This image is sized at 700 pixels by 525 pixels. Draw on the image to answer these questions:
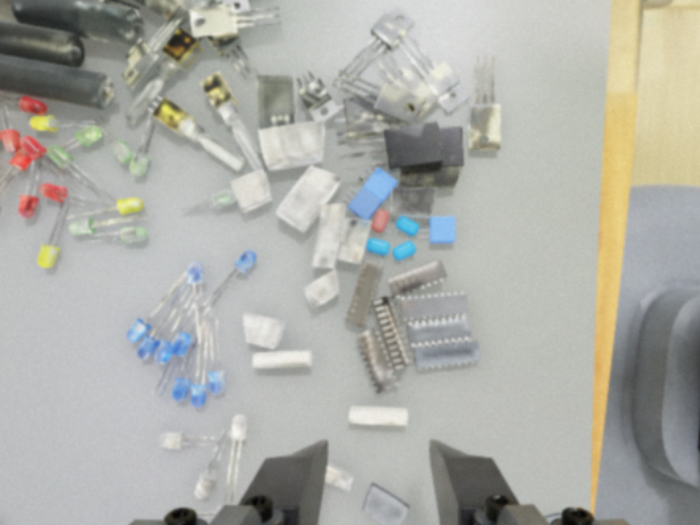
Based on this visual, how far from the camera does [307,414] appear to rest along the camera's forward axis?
0.627 feet

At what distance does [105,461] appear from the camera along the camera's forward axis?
7.64 inches

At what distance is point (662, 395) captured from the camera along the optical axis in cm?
56.1

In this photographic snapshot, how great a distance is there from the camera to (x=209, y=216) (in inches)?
7.87

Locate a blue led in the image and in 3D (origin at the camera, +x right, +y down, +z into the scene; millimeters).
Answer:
[248,257], at (-38, -2, 191)

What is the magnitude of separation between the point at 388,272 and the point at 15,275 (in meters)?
0.15

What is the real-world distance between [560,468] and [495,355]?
4.9 cm

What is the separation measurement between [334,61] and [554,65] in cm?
8.9

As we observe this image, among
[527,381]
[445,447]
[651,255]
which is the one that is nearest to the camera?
[445,447]

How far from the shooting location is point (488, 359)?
18.9cm

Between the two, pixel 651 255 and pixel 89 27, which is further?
pixel 651 255

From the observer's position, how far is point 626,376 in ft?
2.05

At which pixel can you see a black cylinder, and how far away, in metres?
(86, 92), 0.193 metres

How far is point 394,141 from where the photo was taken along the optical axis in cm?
18.8

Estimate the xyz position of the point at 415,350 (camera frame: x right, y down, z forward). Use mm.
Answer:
(25, 33, 186)

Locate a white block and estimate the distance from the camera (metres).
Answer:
[386, 418], 0.183 metres

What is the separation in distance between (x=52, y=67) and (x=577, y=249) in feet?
0.70

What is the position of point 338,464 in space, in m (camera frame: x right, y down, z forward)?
(-0.004, 0.078, 0.189)

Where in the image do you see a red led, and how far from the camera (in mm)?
[29,106], 202 mm

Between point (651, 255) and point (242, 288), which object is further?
point (651, 255)

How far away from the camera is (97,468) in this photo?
0.19 meters
